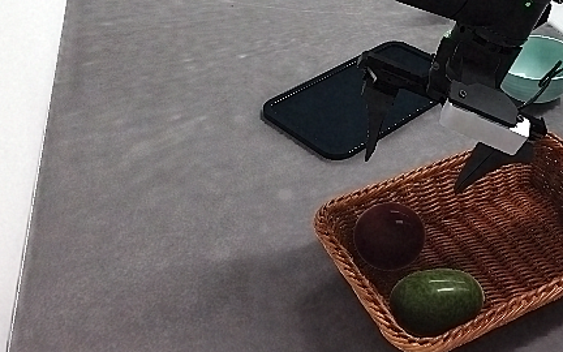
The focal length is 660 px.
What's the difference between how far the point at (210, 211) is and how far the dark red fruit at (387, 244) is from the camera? by 155 mm
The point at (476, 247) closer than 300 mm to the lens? Nope
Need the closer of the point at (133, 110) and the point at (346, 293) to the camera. The nearer one is the point at (346, 293).
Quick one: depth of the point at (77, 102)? It's roughly 967 mm from the lens.
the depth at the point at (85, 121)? Approximately 927 mm.
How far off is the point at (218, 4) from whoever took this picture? About 1184 mm.
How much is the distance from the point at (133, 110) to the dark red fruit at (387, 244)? About 473 mm apart.
